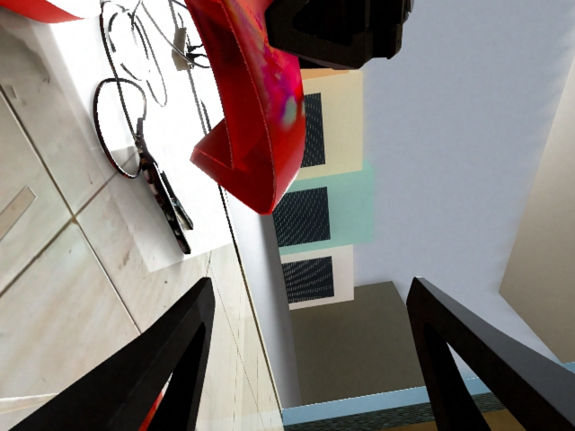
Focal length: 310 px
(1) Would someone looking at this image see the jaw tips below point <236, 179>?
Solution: Yes.
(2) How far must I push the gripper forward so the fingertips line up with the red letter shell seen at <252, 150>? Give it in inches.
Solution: 6.2 inches.
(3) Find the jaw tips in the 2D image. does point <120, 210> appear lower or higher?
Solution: Higher.
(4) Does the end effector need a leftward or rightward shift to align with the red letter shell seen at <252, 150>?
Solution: Left.
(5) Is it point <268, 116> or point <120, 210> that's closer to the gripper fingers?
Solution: Point <268, 116>.
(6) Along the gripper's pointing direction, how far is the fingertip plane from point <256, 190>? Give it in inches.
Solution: 5.3 inches.
